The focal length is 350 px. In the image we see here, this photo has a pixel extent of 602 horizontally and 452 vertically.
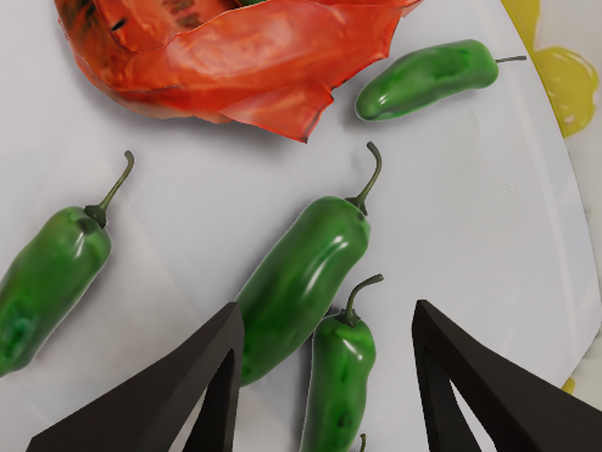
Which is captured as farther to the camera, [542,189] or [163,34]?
[542,189]

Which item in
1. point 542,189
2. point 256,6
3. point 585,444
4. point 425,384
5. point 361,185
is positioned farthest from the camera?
point 542,189

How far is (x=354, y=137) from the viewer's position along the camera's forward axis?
0.687ft

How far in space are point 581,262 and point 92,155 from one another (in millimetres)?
469

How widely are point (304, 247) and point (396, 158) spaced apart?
9.7 centimetres

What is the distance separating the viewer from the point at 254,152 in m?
0.193

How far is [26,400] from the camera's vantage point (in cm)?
16.0

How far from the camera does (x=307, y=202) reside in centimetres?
20.5

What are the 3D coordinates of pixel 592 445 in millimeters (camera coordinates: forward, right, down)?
(31, 43, 35)

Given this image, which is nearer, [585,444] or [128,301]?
[585,444]

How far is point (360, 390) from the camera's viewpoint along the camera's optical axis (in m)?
0.184

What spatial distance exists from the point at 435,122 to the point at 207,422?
0.227 m

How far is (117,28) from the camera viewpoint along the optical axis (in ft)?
0.504

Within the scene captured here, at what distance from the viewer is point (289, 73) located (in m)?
0.149

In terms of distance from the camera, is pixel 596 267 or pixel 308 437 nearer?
pixel 308 437

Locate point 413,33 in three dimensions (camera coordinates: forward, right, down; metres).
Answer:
(0.215, 0.080, -0.141)

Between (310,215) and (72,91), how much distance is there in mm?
155

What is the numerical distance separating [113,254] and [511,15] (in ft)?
1.256

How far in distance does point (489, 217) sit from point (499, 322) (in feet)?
0.323

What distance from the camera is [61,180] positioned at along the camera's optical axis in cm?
16.2

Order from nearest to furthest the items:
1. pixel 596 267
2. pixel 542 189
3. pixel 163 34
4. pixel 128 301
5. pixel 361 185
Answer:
1. pixel 163 34
2. pixel 128 301
3. pixel 361 185
4. pixel 542 189
5. pixel 596 267

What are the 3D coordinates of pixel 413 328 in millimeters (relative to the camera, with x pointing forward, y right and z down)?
(106, 36, 34)

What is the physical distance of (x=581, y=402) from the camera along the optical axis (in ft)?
0.136
